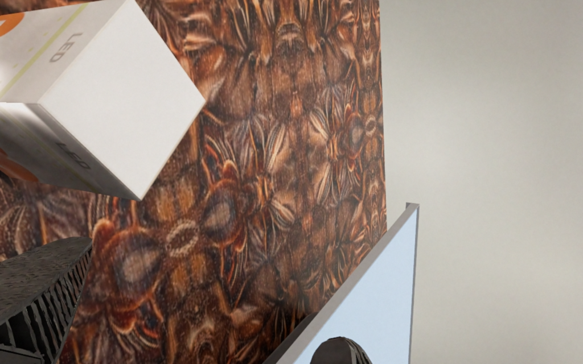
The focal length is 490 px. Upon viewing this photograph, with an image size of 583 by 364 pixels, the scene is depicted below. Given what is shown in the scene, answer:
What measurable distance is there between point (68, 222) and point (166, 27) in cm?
12.4

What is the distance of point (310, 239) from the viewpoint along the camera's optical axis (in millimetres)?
454

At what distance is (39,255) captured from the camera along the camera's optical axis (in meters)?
0.16

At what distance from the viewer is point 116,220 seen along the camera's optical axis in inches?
10.56

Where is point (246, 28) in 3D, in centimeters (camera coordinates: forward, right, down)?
(34.4, -3.2, -10.9)

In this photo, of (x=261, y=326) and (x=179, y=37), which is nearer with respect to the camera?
(x=179, y=37)

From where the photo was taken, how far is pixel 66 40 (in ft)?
0.51

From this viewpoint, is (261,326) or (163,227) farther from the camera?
(261,326)

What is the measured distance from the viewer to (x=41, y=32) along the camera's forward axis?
16.9 centimetres

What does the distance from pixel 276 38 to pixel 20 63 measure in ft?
0.79

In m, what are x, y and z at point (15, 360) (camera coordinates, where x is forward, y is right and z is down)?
(0.125, -0.071, 0.046)

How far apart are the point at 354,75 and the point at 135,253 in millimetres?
303

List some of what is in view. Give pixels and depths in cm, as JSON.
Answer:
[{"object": "flat rectangular panel", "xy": [291, 342], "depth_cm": 41.4}]

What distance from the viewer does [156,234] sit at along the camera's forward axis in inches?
11.54

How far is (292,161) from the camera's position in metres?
0.41

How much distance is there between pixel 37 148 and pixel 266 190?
0.754 ft

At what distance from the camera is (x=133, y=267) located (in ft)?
0.92

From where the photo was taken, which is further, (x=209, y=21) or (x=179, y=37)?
(x=209, y=21)
